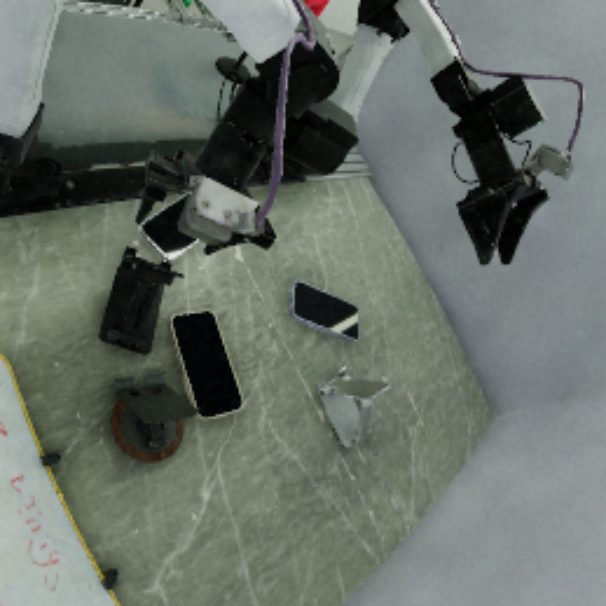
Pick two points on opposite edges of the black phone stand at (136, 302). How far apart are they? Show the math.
Physical size ≈ 7.1 cm
Endpoints: (110, 291), (158, 311)
Size in pixels = √((158 − 110)² + (311 − 291)²) = 52 px
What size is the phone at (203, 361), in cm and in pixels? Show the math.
Physical size ≈ 15.2 cm
Endpoints: (187, 311), (222, 416)
Size in pixels = √((222 − 187)² + (416 − 311)²) = 111 px
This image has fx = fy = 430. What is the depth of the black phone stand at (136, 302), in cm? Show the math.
Depth = focal length × physical size ÷ size in pixels = 430 × 7.1 ÷ 52 = 58.7 cm
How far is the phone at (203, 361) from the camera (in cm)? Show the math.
Depth = focal length × physical size ÷ size in pixels = 430 × 15.2 ÷ 111 = 58.9 cm
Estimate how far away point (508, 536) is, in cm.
43.7
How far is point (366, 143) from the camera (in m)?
1.111
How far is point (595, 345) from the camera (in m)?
0.718
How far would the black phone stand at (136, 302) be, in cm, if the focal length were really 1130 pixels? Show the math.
Depth = focal length × physical size ÷ size in pixels = 1130 × 7.1 ÷ 52 = 154.3 cm
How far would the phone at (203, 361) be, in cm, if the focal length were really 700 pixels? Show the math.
Depth = focal length × physical size ÷ size in pixels = 700 × 15.2 ÷ 111 = 95.9 cm
